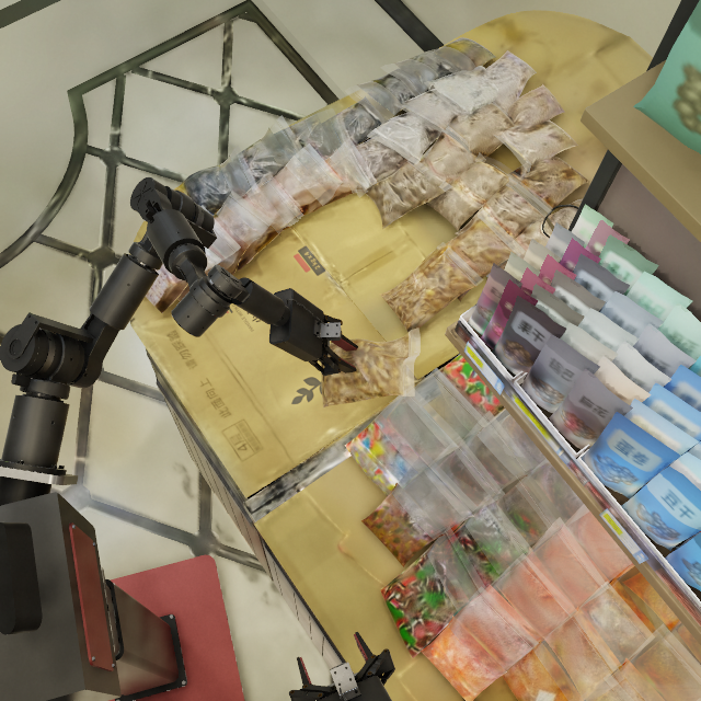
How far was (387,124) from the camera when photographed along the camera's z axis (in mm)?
2010

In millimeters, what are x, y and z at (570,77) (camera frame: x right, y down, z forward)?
(561, -698, 2208)

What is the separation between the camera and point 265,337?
1.891 metres

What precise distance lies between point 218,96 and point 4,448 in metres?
2.031

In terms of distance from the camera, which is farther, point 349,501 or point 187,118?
point 187,118

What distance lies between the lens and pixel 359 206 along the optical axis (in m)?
2.017

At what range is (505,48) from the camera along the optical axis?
223.9 cm

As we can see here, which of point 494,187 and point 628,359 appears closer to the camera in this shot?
point 628,359

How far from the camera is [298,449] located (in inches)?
70.40

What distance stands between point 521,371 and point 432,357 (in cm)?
46.0

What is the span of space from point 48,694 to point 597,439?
35.60 inches

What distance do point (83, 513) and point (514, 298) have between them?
1711mm

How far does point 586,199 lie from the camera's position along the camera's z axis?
4.660 feet

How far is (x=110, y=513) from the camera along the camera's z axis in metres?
2.560

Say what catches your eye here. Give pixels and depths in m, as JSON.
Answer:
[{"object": "tan nut bag", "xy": [379, 367], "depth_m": 1.568}]

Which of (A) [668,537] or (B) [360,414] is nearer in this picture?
(A) [668,537]

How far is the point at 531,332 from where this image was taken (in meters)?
1.320

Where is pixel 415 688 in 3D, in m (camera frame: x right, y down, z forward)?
(0.121, 0.625, 1.599)
